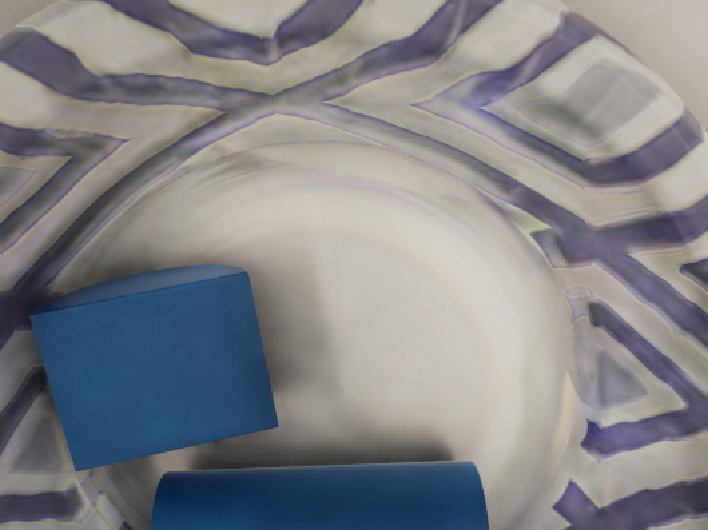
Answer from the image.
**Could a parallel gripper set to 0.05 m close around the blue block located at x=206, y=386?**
Yep

